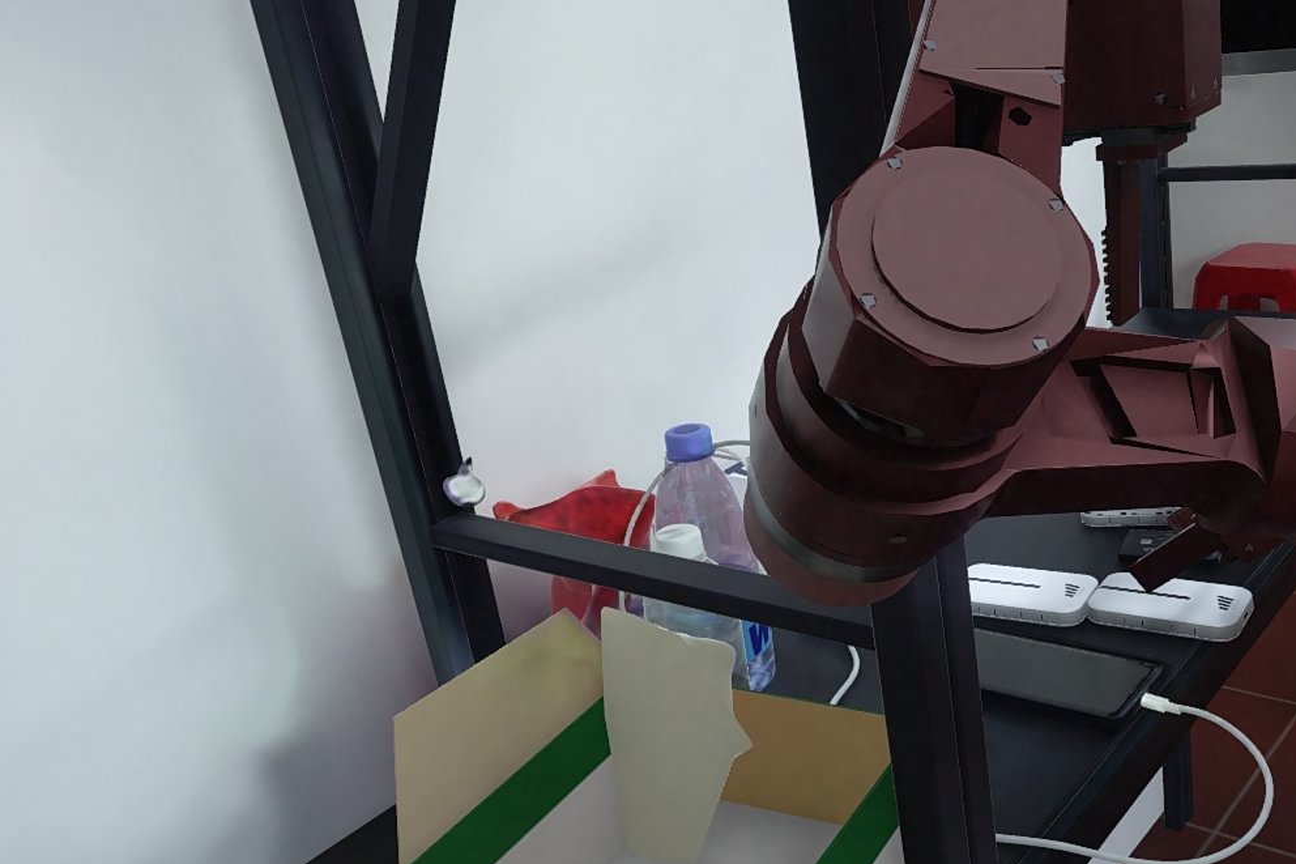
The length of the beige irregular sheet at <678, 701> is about 14 cm.
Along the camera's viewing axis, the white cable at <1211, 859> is 70 cm out.
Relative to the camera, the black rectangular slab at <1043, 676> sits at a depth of 85 cm.
